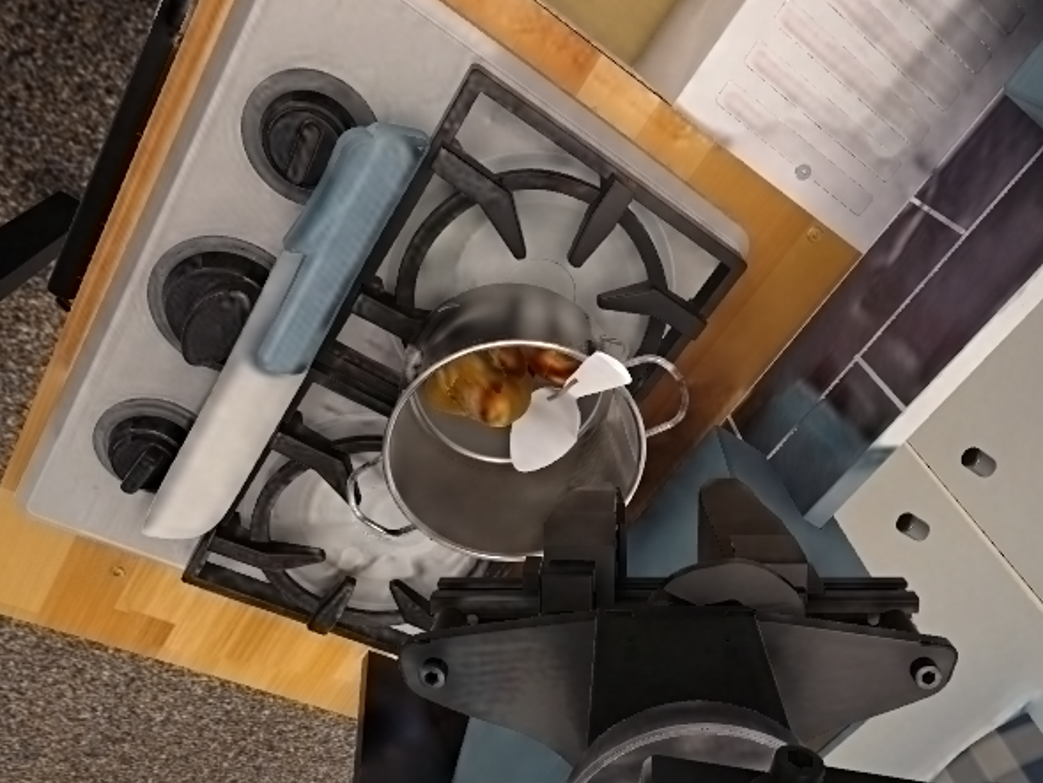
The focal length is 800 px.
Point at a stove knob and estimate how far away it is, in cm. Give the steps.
Location: (312, 116)
Opposite edges: (274, 171), (326, 95)
Span in the image = √((326 - 274)² + (171 - 95)²) = 92 px
True span ≈ 3.3 cm
Depth = focal length × true span / span in the image = 800 × 3.3 / 92 = 28.7 cm
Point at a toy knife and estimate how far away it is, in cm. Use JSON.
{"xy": [353, 186], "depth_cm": 28.5}
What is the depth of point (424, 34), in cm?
28.5
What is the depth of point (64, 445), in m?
0.35
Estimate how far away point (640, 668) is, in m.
0.13
